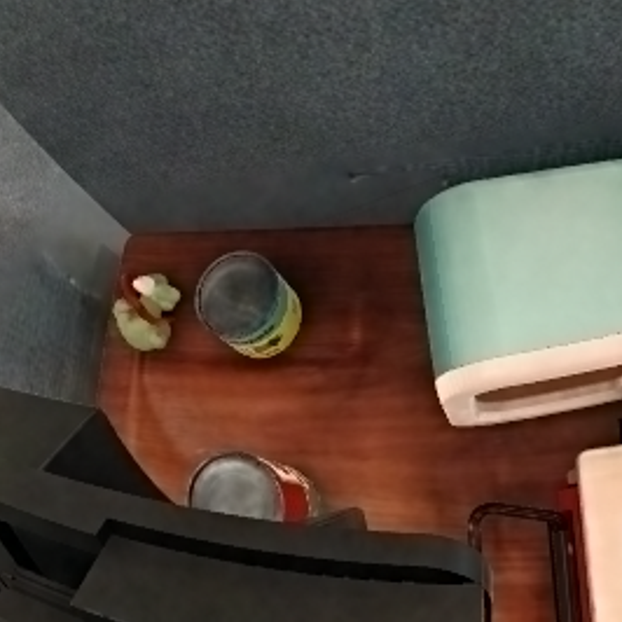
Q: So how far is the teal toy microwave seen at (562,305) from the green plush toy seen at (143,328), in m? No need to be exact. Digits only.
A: 0.32
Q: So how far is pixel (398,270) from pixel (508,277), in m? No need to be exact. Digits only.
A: 0.18
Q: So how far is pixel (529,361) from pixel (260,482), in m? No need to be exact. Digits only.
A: 0.18
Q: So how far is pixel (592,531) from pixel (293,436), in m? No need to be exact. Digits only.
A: 0.22
